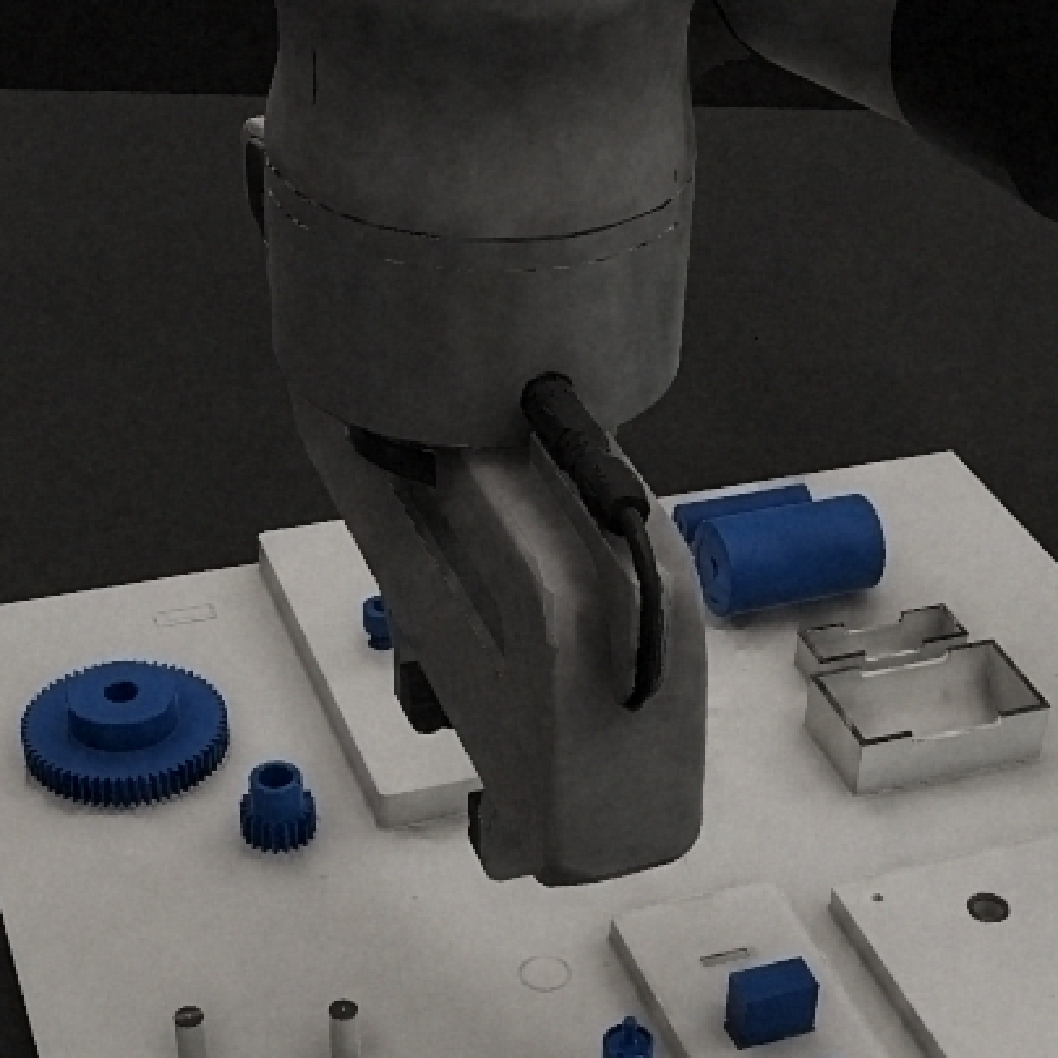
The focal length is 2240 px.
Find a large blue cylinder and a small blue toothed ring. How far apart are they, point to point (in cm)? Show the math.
Large blue cylinder: pixel (753, 573), depth ~ 74.8 cm
Small blue toothed ring: pixel (262, 821), depth ~ 65.6 cm
Gap across the image ~ 17.0 cm
Depth gap = 74.8 - 65.6 = 9.2 cm
Total distance = sqrt(gap across the image**2 + depth gap**2) = sqrt(17.0**2 + 9.2**2) = 19.3 cm
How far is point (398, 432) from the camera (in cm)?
45.5
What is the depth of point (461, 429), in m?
0.452
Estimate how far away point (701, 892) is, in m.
0.658
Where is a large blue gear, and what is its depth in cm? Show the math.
Location: (79, 737)
Opposite edges: (20, 734), (229, 734)
Apparent span = 229 - 20 = 209 px
True span ~ 6.3 cm
Distance = focal length * true span / apparent span = 2240 * 6.3 / 209 = 67.5 cm
